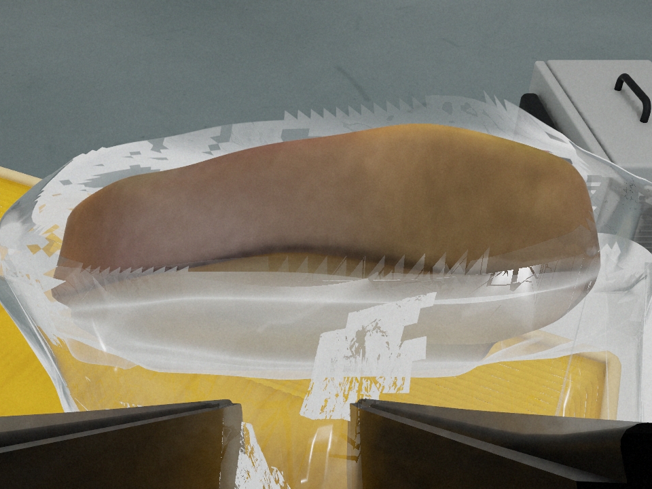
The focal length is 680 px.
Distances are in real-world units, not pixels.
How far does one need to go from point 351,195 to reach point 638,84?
150.7cm

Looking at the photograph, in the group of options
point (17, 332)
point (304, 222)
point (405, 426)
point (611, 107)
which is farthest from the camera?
point (611, 107)

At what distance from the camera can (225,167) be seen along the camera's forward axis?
0.102 metres

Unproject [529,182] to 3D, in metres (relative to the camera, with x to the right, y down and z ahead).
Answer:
(0.032, -0.010, 0.106)

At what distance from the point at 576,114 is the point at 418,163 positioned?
132.3 centimetres

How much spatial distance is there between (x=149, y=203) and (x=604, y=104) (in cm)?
139.1

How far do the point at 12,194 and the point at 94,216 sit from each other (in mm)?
332

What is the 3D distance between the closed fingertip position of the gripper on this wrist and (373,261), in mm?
28

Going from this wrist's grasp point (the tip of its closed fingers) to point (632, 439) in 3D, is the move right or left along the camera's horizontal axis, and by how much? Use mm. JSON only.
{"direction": "right", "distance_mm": 20}

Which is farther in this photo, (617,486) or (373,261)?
(373,261)

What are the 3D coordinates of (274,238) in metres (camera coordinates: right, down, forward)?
(-0.008, -0.001, 0.098)

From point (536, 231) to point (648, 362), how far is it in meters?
0.333

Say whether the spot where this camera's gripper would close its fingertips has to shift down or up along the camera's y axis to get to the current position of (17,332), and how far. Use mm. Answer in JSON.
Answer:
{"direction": "down", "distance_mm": 28}

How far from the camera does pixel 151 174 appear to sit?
106 mm

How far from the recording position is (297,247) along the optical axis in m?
0.098

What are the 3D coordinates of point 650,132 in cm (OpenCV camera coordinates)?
(59.7, -20.5, 125.2)

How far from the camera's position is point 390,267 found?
10.2cm

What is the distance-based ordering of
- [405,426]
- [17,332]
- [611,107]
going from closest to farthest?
1. [405,426]
2. [17,332]
3. [611,107]

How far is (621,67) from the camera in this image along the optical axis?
1488 mm

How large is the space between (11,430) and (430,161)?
8.2 cm

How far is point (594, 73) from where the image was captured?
146.1 centimetres

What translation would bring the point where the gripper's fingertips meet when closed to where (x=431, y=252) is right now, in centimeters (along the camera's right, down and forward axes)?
(2.0, -2.2, 1.8)

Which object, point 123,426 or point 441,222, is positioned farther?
point 441,222

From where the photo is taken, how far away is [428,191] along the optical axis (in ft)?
0.334

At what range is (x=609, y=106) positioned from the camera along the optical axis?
4.380ft

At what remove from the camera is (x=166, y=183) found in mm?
104
